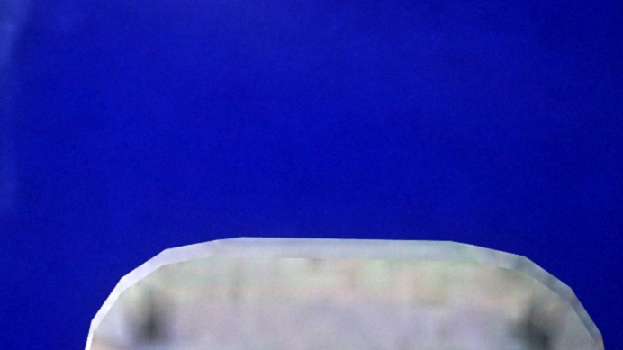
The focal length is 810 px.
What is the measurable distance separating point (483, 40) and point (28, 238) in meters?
0.116

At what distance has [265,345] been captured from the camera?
81 millimetres

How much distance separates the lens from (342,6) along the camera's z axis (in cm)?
19.2

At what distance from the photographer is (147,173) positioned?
19.0 centimetres

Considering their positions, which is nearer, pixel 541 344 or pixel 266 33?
pixel 541 344

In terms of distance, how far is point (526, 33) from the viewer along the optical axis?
0.190 metres

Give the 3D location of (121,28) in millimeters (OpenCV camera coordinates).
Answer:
(-45, -35, 193)

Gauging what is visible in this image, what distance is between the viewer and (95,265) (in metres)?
0.188

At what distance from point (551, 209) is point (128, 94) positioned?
0.333 feet

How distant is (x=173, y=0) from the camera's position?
19.3cm

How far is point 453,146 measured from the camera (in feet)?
0.616

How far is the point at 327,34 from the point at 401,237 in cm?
5.0

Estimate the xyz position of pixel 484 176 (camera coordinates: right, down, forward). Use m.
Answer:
(0.040, 0.000, 0.187)

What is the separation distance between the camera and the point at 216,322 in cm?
8.2

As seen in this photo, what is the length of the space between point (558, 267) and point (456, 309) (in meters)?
0.112

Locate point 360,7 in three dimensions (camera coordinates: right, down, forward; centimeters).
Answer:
(1.2, -3.9, 19.2)

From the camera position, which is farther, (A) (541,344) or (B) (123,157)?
(B) (123,157)

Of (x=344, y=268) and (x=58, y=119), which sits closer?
(x=344, y=268)

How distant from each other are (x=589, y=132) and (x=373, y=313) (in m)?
0.123

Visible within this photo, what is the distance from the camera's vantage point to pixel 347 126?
0.620 feet

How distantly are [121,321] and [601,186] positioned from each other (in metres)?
0.134
